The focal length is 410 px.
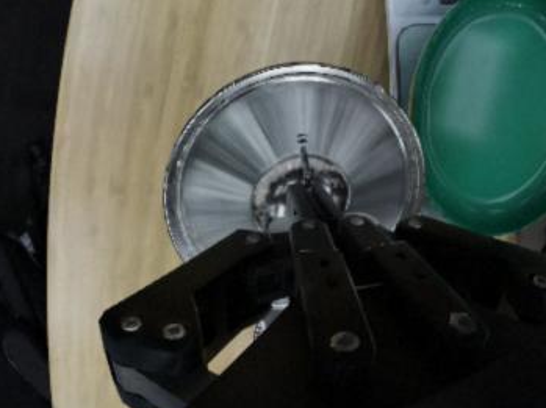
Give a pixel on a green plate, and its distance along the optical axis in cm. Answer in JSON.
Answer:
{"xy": [479, 99], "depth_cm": 26.4}

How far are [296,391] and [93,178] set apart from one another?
0.254m

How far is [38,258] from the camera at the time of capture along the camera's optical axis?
1029 mm

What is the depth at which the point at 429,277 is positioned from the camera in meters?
0.091

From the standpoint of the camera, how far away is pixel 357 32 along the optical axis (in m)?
0.262

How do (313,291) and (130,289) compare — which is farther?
(130,289)

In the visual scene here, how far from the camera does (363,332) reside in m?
0.075

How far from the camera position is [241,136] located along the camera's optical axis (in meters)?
0.166

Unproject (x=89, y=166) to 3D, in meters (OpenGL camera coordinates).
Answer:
(-0.132, 0.025, -0.274)

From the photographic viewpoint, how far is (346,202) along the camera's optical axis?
0.182m

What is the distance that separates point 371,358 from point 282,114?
11.6 centimetres

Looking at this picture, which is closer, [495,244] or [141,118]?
[495,244]

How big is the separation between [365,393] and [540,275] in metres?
0.062

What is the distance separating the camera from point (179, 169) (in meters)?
0.168

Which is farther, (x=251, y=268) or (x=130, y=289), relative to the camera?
(x=130, y=289)

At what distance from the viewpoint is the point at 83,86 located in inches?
9.93

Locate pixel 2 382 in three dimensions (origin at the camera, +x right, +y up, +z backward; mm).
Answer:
(-598, -438, -738)

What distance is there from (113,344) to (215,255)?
3.9cm
